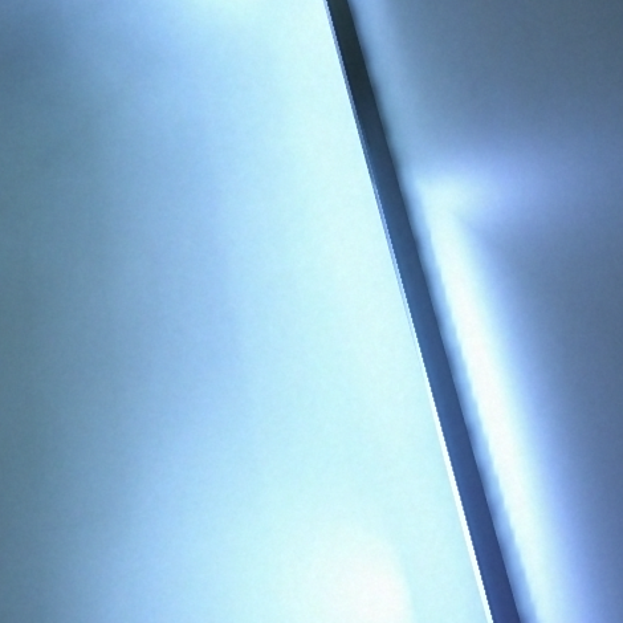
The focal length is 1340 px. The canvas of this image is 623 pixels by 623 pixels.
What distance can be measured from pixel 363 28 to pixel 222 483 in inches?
6.57

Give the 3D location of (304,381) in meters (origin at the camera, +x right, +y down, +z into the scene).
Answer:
(-0.003, 0.024, 0.470)

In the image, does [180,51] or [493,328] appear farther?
[180,51]

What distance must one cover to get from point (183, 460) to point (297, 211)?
116 mm

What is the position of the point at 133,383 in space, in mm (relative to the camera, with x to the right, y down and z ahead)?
(-63, 26, 476)

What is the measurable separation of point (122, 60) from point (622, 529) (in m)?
0.405

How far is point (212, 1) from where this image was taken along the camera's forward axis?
599mm

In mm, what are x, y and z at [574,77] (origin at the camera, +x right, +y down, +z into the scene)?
(41, -36, 207)

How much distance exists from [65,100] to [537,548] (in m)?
0.334

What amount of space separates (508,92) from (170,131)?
1.020 feet

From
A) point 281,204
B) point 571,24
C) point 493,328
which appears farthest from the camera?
point 281,204

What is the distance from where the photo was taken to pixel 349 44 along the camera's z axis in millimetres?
494

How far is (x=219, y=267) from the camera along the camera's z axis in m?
0.505

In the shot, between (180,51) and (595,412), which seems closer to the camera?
(595,412)

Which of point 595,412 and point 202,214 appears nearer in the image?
point 595,412

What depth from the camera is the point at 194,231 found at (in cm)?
51.7

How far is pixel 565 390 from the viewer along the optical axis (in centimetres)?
25.2

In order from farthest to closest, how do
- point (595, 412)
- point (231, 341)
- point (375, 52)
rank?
point (231, 341), point (375, 52), point (595, 412)

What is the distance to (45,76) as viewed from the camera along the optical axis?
0.578m

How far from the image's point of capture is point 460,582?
0.419 meters

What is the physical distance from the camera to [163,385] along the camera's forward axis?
0.475 m

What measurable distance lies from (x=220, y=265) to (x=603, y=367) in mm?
298

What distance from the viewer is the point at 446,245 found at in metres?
0.370
